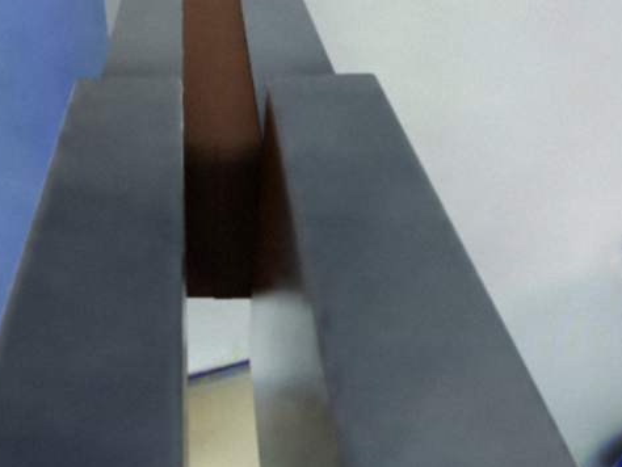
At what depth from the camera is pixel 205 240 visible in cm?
4.7

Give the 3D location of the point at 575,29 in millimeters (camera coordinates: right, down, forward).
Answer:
(41, -33, 115)

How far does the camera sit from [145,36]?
0.160 feet

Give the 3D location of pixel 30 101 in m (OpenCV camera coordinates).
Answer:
(-0.042, -0.020, 0.094)

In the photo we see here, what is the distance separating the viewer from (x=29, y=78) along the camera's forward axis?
0.300 feet

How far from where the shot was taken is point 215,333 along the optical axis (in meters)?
0.151

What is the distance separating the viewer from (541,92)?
0.123m

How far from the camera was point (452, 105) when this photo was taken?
12.0 centimetres

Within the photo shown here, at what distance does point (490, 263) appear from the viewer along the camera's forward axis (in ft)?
0.509

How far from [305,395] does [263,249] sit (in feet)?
0.049

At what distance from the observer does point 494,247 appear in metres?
0.152

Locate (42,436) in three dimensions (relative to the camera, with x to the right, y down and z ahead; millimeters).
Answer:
(-9, 7, 21)

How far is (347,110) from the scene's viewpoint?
36mm
